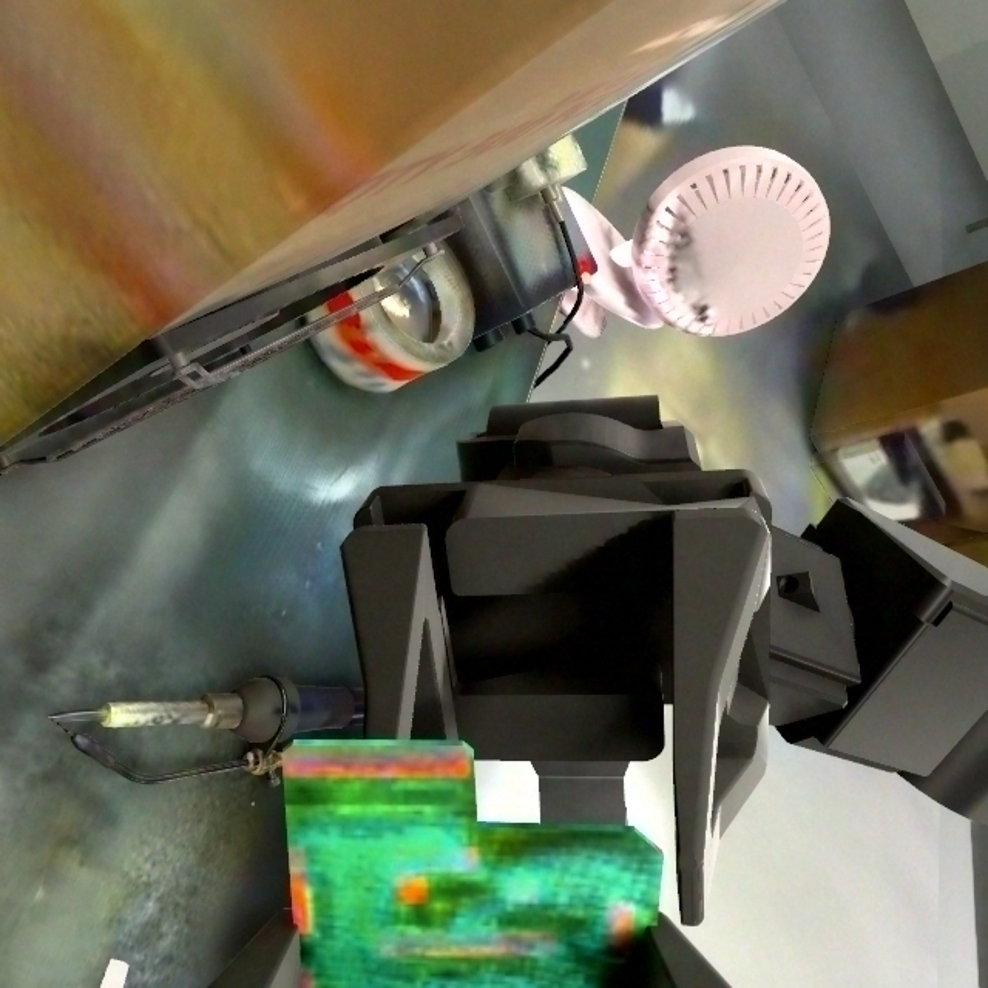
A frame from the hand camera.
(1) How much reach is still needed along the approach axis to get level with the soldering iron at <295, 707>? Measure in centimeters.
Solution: 23.4 cm
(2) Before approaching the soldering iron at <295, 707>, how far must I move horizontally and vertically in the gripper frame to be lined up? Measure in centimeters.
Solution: left by 7.5 cm and down by 11.0 cm
